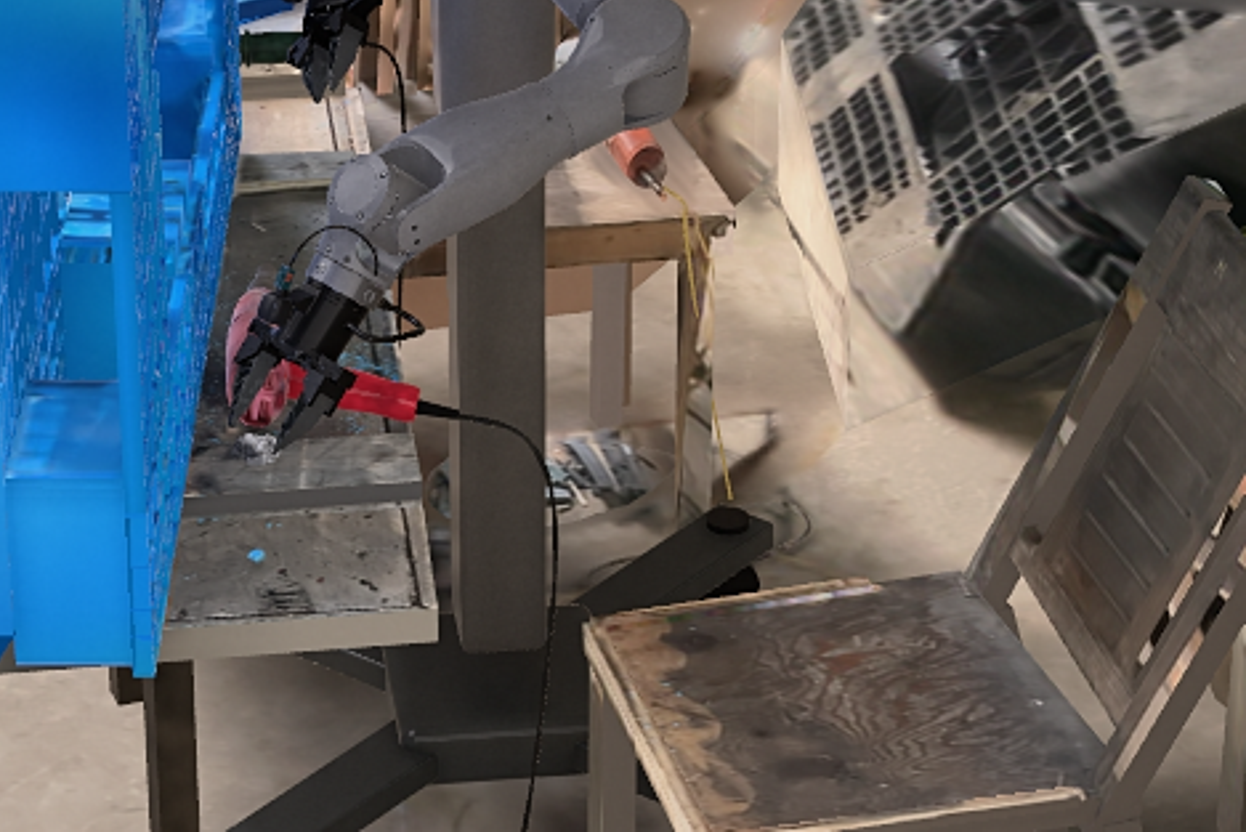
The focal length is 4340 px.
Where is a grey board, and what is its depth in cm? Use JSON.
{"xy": [272, 485], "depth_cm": 415.6}
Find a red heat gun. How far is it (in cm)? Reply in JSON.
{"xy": [378, 392], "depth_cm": 429.9}
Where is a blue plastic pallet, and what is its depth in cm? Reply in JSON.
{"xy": [81, 394], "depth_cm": 390.9}
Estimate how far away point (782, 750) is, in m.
4.363
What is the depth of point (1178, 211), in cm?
442.9
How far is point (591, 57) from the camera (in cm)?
425.0
